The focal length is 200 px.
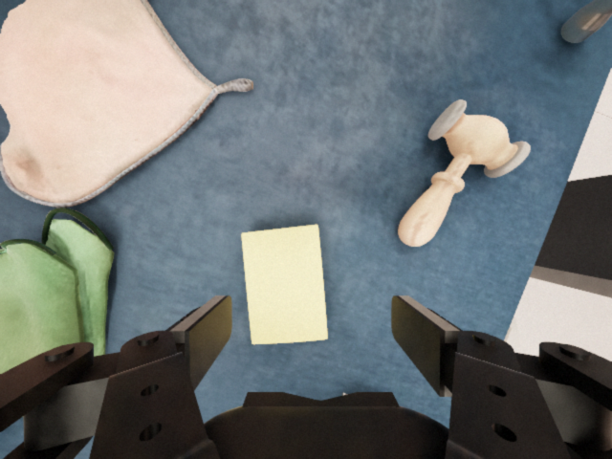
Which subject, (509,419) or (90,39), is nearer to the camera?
(509,419)

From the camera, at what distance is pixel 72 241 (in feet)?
0.58

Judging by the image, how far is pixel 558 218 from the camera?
30.2cm

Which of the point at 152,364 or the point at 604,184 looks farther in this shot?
the point at 604,184

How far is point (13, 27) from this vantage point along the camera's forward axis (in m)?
0.16

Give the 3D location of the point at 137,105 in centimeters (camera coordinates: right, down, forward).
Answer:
(-15.2, -11.2, 18.1)

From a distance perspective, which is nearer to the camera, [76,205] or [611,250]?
[76,205]

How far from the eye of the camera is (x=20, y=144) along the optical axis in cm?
16.7

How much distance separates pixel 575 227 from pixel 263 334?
437 millimetres

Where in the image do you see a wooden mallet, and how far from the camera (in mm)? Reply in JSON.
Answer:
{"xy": [475, 131], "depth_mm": 159}

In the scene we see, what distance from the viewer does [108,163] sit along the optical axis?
18.3cm

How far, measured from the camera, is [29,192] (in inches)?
7.11

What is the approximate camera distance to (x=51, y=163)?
0.578ft

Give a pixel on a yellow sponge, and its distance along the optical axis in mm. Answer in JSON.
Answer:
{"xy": [298, 277], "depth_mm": 172}

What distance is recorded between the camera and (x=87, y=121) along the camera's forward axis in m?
0.17

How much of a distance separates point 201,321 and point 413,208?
0.17 m

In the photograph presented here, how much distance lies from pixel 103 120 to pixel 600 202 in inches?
22.62

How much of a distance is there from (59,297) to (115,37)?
233mm

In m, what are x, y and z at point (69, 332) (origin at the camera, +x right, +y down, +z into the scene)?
(-0.212, 0.092, 0.180)
